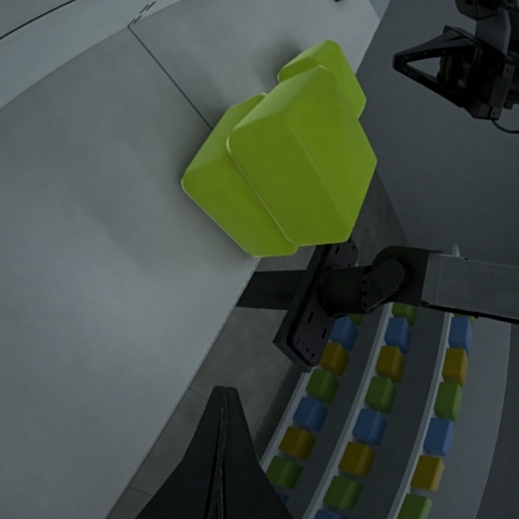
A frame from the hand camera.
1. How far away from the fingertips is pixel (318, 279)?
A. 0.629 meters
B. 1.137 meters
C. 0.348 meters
C
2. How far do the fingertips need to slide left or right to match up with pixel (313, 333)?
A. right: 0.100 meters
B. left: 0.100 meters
A
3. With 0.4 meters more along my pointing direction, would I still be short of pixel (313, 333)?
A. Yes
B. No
B
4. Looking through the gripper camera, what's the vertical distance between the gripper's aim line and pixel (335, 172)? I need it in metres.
up: 0.009 meters
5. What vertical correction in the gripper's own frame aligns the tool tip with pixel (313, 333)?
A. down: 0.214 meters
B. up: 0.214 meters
A
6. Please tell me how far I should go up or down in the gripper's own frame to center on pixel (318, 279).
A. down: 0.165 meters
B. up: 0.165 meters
A
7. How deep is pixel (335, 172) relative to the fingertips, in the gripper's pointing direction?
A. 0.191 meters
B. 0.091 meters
A
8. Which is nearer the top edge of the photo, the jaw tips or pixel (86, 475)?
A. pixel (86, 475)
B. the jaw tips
B
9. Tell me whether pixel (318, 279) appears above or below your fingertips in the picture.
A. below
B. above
B
